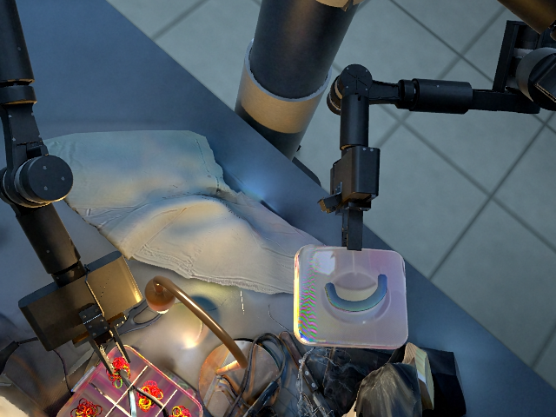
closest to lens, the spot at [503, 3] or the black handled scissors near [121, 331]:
the spot at [503, 3]
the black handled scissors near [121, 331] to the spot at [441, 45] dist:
1.872 m
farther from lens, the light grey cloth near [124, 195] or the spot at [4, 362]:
the light grey cloth near [124, 195]
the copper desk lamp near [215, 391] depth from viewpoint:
0.930 m
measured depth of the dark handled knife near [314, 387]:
0.950 m
